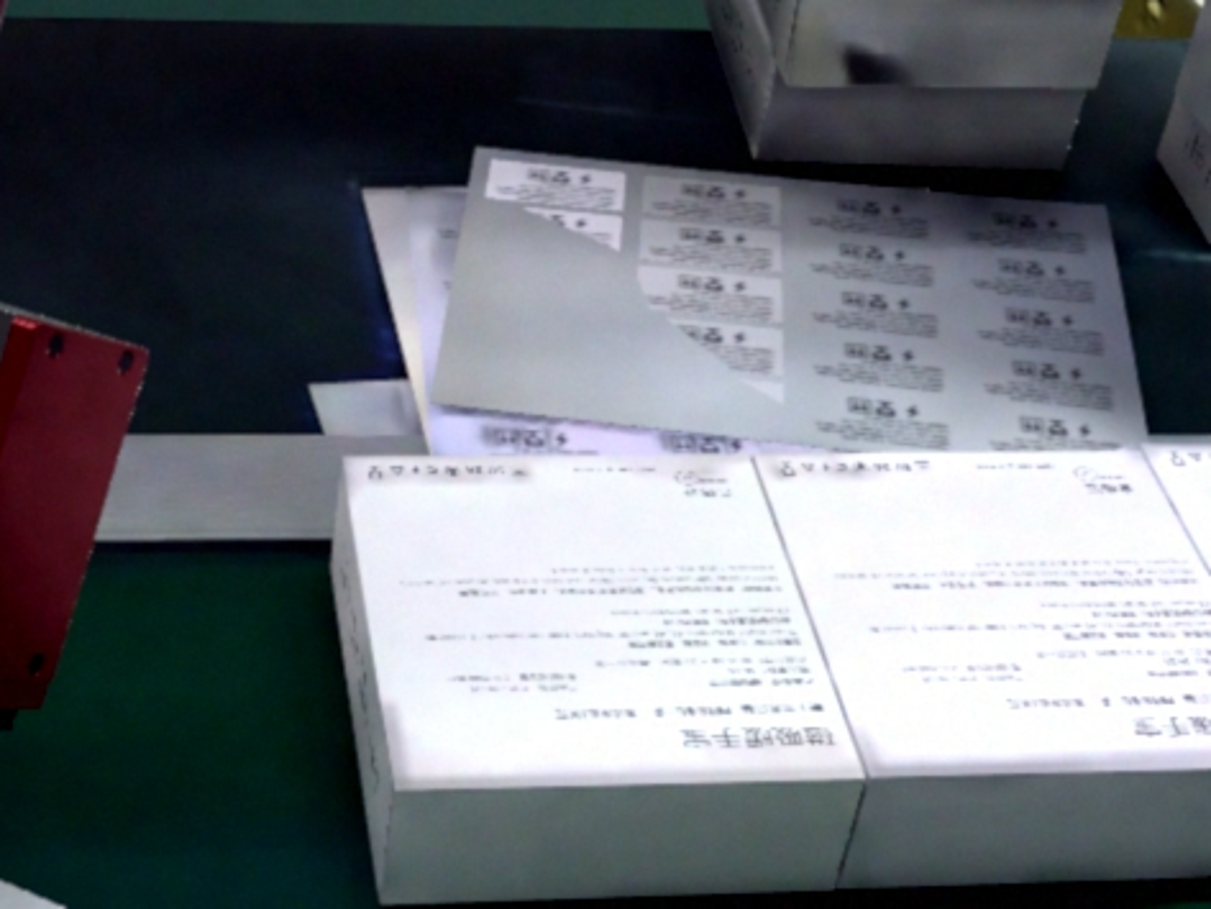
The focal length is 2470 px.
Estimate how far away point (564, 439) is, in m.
0.777
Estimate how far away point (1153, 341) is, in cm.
86.8
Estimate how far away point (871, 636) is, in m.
0.665
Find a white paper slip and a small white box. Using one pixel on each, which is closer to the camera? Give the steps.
White paper slip: at (769, 201), depth ~ 90.8 cm
Small white box: at (515, 697), depth ~ 63.4 cm
Depths: 63.4 < 90.8
Closer to the camera: small white box
